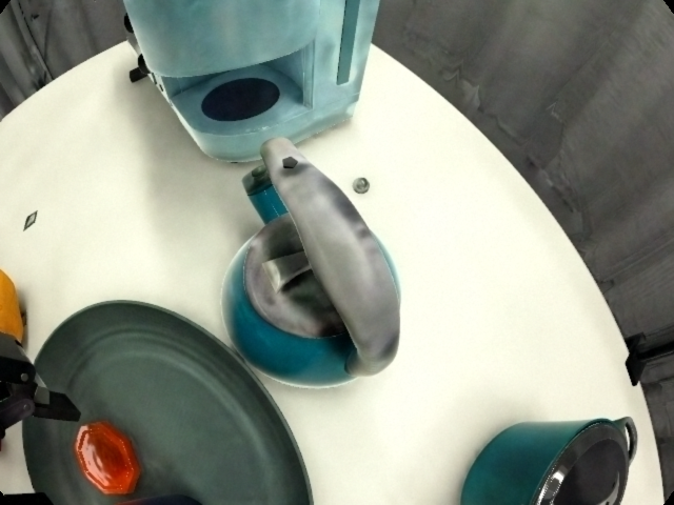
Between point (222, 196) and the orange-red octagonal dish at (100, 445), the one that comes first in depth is the orange-red octagonal dish at (100, 445).
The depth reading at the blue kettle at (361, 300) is 3.6 inches.
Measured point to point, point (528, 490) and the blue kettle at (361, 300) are 6.0 inches apart.
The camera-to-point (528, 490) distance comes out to 3.6 inches.
